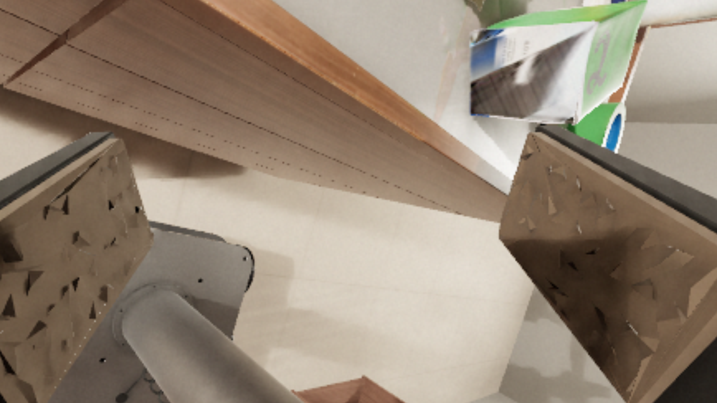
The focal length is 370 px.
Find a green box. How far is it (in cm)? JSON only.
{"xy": [534, 65], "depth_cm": 30.7}
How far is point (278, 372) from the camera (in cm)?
171.7
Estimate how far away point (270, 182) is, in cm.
142.0
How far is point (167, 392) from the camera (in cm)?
68.3
